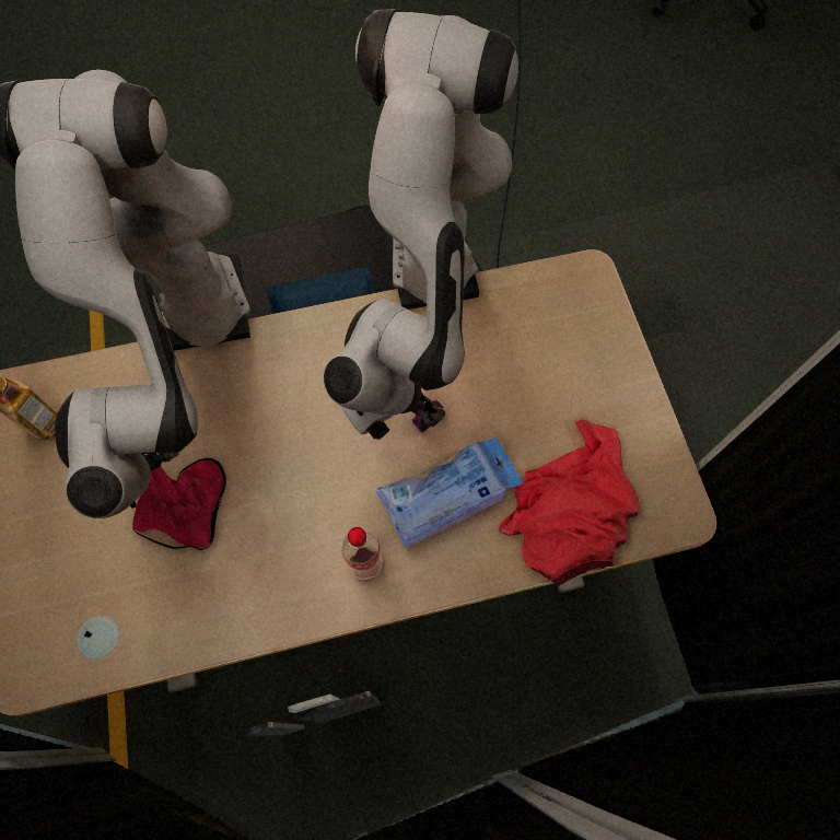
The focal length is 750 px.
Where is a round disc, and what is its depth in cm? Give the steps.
Position in the image: (105, 632)
Edges: (85, 624), (110, 649)
Size in the image = √((110 − 85)² + (649 − 624)²) = 35 px
True size ≈ 6.8 cm
Depth = focal length × true size ÷ size in the image = 750 × 6.8 ÷ 35 = 145.7 cm
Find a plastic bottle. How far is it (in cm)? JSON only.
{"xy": [20, 406], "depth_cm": 138.3}
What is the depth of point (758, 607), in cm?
140.7
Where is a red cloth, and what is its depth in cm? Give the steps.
Position in the image: (573, 517)
Edges: (540, 467), (618, 545)
Size in the image = √((618 − 540)² + (545 − 467)²) = 110 px
True size ≈ 21.1 cm
Depth = focal length × true size ÷ size in the image = 750 × 21.1 ÷ 110 = 143.9 cm
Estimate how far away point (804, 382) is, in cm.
117.8
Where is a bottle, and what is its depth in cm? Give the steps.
Position in the image: (359, 564)
Edges: (343, 558), (380, 550)
Size in the image = √((380 − 343)² + (558 − 550)²) = 38 px
True size ≈ 6.3 cm
Depth = focal length × true size ÷ size in the image = 750 × 6.3 ÷ 38 = 124.3 cm
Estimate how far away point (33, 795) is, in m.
1.22
